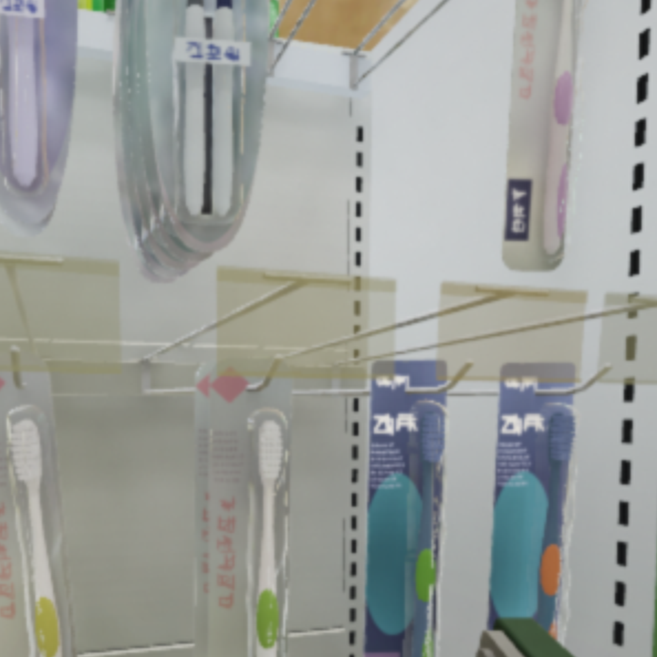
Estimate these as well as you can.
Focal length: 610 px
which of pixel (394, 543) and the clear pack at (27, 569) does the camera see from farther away pixel (394, 543)
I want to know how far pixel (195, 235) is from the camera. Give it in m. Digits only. 0.342
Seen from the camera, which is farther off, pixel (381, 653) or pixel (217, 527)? pixel (381, 653)
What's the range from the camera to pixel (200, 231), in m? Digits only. 0.343
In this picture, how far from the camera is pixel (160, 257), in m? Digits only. 0.381
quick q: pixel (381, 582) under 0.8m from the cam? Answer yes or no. yes
